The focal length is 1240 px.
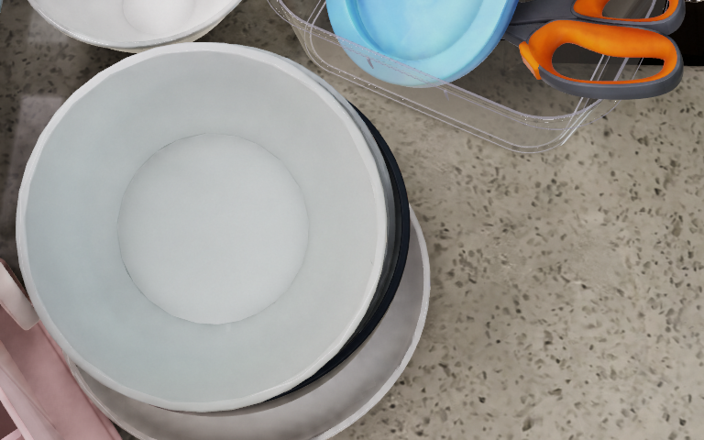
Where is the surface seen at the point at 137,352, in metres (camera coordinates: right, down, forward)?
(-0.092, 0.057, 0.532)

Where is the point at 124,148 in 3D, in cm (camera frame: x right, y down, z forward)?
(-10.1, -3.2, 55.1)

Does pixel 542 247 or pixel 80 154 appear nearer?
pixel 80 154

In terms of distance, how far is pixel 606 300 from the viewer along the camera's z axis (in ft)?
2.01

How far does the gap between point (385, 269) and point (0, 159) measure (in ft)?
0.75

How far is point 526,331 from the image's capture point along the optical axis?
607 millimetres

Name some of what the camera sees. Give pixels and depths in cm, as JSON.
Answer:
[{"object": "pale bowl", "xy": [175, 233], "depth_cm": 56.0}]

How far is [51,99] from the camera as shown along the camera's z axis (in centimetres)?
67.1

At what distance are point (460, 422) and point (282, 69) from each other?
19.4cm

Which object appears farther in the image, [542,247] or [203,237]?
[542,247]

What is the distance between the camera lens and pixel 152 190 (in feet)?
1.84

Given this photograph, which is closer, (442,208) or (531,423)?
(531,423)

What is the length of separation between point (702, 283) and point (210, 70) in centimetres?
26.7

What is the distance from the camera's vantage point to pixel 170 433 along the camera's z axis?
56.8 centimetres

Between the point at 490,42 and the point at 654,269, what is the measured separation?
13.9cm

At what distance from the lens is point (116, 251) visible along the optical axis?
55.8 cm

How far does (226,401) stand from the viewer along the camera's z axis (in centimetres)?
50.6

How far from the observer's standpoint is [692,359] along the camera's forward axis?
0.60 metres
